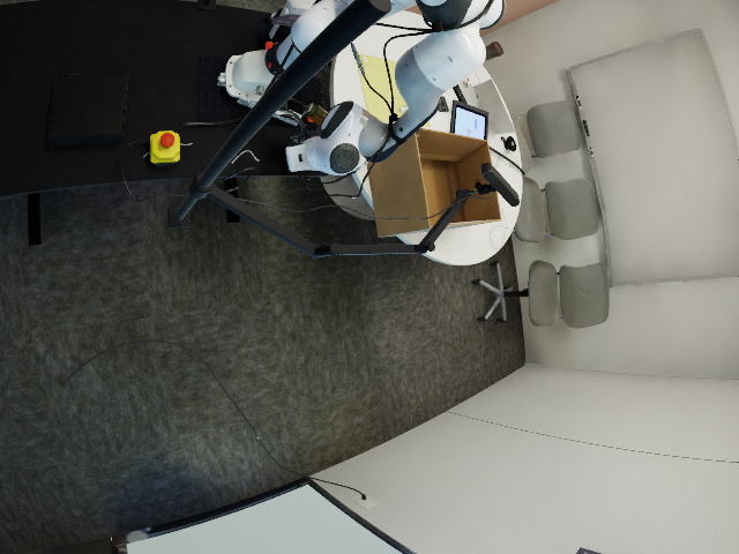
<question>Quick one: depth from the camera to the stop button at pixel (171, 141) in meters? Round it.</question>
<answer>0.7 m</answer>
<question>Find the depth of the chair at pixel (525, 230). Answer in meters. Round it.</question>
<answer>2.4 m</answer>
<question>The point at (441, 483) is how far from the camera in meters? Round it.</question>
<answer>1.7 m</answer>
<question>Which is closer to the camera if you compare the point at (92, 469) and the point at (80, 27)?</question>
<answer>the point at (80, 27)</answer>
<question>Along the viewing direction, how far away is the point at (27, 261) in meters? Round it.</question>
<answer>1.1 m</answer>
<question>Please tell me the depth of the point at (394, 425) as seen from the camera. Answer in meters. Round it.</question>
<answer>2.3 m</answer>
